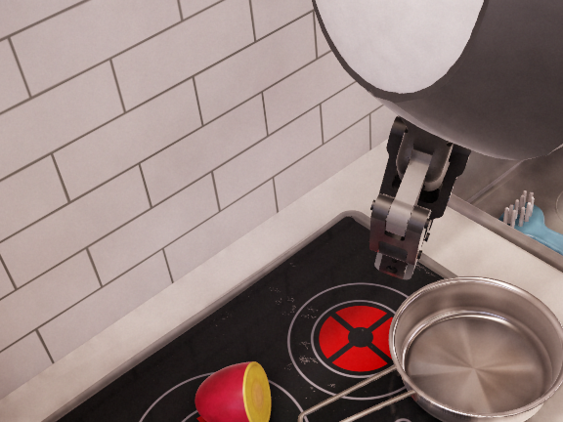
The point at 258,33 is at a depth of 49.7cm.
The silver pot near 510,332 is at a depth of 49.3cm.
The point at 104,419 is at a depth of 47.5cm.
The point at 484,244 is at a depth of 55.7cm.
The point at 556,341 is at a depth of 46.0cm.
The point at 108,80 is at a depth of 43.6cm.
